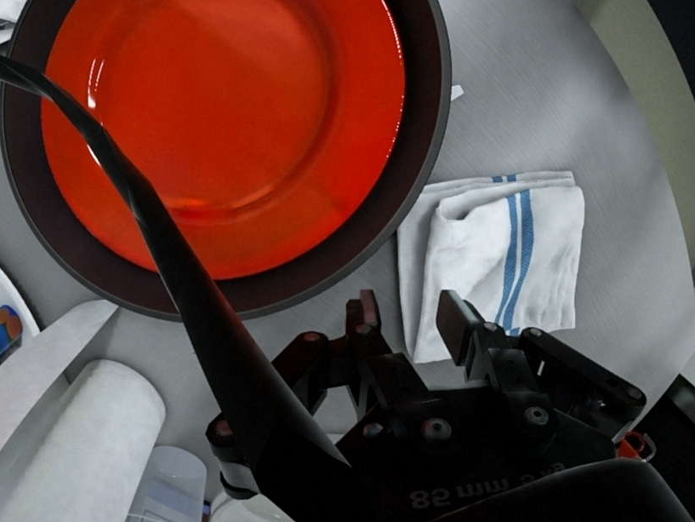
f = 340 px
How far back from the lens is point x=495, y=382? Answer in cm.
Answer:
about 8.7cm
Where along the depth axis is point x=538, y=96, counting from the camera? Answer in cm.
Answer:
about 23.3cm
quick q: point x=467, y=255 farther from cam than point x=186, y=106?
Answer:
yes
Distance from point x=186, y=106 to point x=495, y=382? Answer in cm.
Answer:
about 22.4cm
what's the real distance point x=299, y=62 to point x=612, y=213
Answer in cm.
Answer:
about 33.8cm
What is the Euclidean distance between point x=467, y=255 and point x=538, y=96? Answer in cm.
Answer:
about 15.7cm
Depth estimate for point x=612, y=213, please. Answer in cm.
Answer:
about 28.2cm
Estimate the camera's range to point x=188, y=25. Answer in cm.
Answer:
about 16.7cm
